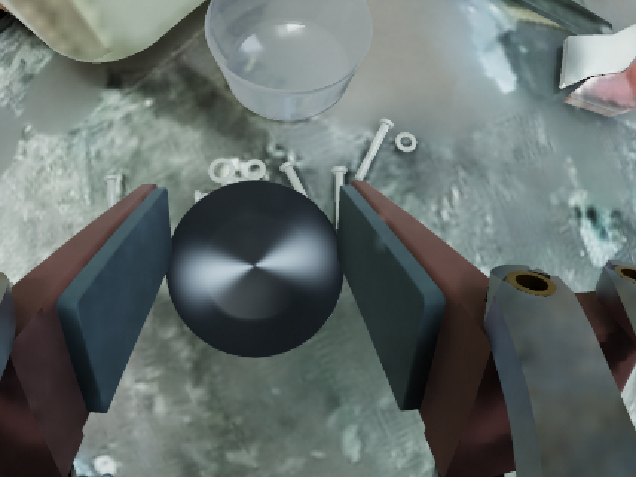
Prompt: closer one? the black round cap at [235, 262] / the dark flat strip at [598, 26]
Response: The closer one is the black round cap.

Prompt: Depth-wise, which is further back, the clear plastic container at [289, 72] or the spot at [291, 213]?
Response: That's the clear plastic container at [289, 72].

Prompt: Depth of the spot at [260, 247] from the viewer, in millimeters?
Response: About 106mm from the camera.

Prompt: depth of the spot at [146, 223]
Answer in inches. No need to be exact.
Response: Close to 3in.

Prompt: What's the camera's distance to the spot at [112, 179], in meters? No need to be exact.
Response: Somewhere near 0.17m.

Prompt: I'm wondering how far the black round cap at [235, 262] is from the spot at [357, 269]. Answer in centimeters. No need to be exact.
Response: approx 3cm

